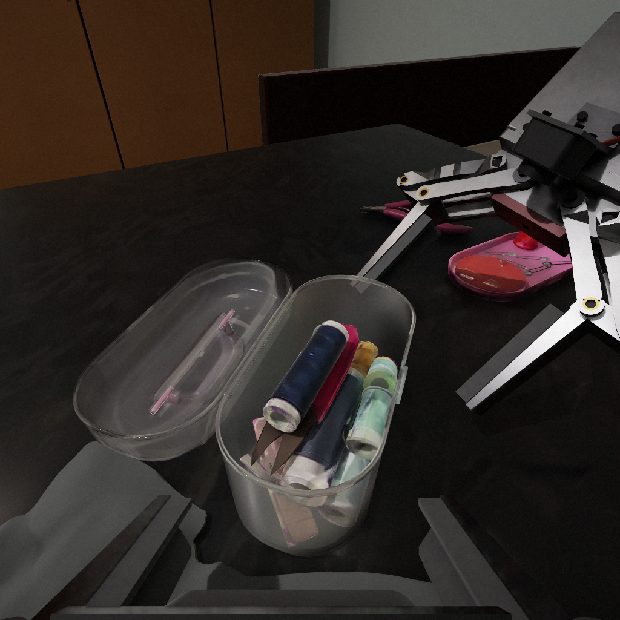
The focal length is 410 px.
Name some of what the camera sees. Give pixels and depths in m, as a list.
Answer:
- clear plastic box (207, 346): 0.216 m
- pink handled cutting pliers (394, 212): 0.401 m
- navy thread spool (333, 341): 0.196 m

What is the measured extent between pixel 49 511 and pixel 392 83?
0.955 metres

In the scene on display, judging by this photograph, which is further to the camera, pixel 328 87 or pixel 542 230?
pixel 328 87

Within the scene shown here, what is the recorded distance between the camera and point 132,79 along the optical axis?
168.3 centimetres

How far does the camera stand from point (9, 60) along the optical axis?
1.467 meters

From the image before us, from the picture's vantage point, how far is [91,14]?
1509 mm

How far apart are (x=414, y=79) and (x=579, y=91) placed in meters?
0.807

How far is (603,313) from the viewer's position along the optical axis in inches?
7.00

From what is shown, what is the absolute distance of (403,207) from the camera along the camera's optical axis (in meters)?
0.420

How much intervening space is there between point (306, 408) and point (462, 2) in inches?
69.12

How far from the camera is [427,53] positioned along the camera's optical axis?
5.295 ft

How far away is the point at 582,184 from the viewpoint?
0.200 metres

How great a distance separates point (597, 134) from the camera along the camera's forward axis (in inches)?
7.58

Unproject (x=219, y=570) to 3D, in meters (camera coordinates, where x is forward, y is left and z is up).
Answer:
(0.160, 0.035, -0.102)

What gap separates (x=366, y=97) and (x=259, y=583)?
91.1cm

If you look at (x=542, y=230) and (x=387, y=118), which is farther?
(x=387, y=118)

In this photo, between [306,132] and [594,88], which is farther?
[306,132]

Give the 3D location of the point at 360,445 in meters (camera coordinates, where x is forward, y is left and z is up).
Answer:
(0.184, -0.023, -0.061)
